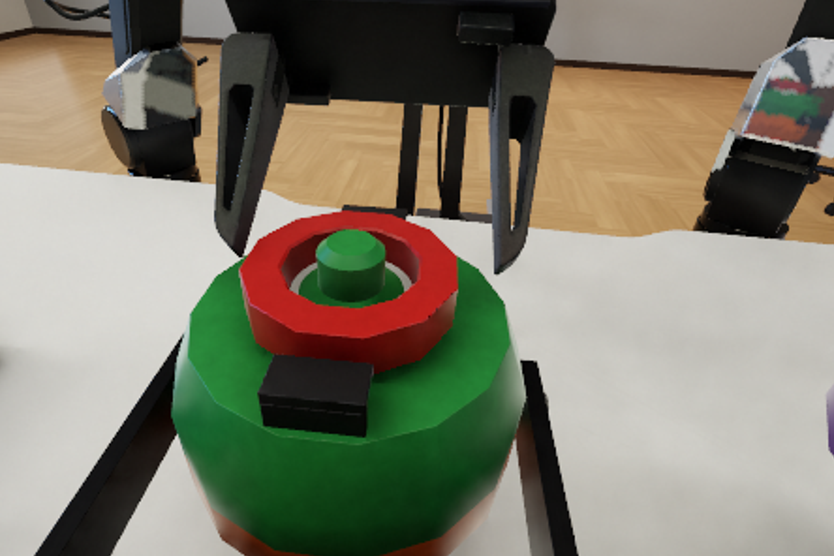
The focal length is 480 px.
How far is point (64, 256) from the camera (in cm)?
39.0
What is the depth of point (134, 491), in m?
0.14
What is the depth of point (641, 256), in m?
0.42
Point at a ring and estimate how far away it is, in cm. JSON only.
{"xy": [416, 245], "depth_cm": 15.0}
